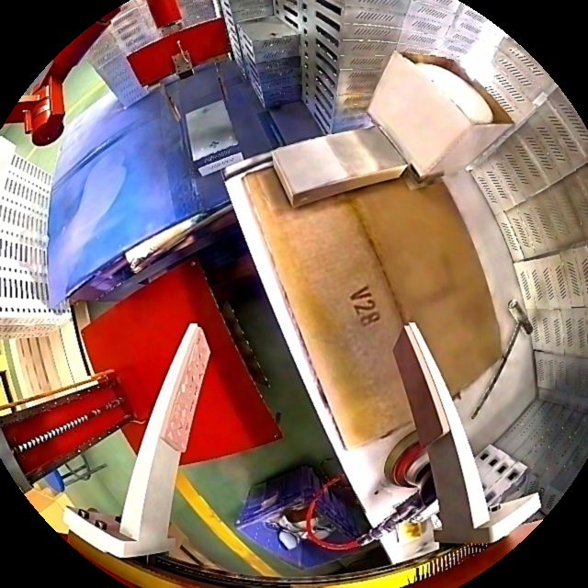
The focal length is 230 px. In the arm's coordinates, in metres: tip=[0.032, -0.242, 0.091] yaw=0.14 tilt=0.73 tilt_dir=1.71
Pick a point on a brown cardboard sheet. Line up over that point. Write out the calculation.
Brown cardboard sheet: at (390, 246)
Going straight down, the gripper lands at: (298, 322)
Gap right in the picture ≈ 0.123 m
Gap up in the picture ≈ 0.097 m
Picture right, in the arm's axes = (cos(yaw), sin(yaw)) = (cos(0.14), sin(0.14)) = (0.990, 0.140)
Picture up, in the arm's axes = (-sin(yaw), cos(yaw)) = (-0.140, 0.990)
Move = gap right × picture right + gap up × picture up = 0.123 × (0.990, 0.140) + 0.097 × (-0.140, 0.990) = (0.108, 0.113) m
Goal = tip + move = (0.032, -0.242) + (0.108, 0.113) = (0.140, -0.129) m
Length of the move = √(0.108² + 0.113²) = 0.156 m
Lined up to begin with (within 0.02 m)? 0.156 ≥ 0.02, so no
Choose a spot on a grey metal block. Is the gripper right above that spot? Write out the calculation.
Grey metal block: at (325, 164)
Going straight down, the gripper lands at: (298, 322)
Gap right in the picture ≈ 0.035 m
Gap up in the picture ≈ 0.191 m
Picture right, in the arm's axes = (cos(yaw), sin(yaw)) = (cos(0.14), sin(0.14)) = (0.990, 0.140)
Picture up, in the arm's axes = (-sin(yaw), cos(yaw)) = (-0.140, 0.990)
Move = gap right × picture right + gap up × picture up = 0.035 × (0.990, 0.140) + 0.191 × (-0.140, 0.990) = (0.008, 0.194) m
Goal = tip + move = (0.032, -0.242) + (0.008, 0.194) = (0.040, -0.048) m
Length of the move = √(0.008² + 0.194²) = 0.194 m
Lined up (within 0.02 m)? 0.194 ≥ 0.02, so no
